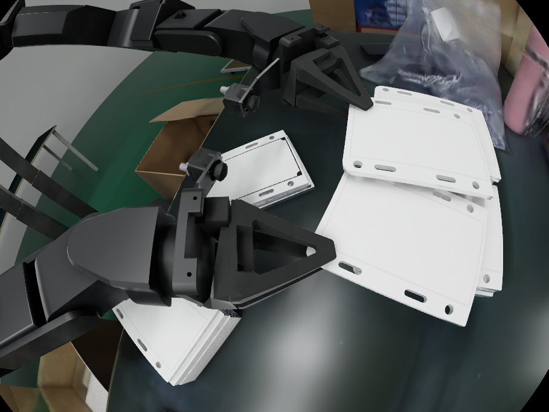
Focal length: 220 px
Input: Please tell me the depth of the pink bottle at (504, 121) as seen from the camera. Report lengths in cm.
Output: 24.1 cm
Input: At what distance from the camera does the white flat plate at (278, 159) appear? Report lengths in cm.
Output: 29.3 cm
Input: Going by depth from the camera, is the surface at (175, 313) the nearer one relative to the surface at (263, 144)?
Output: yes
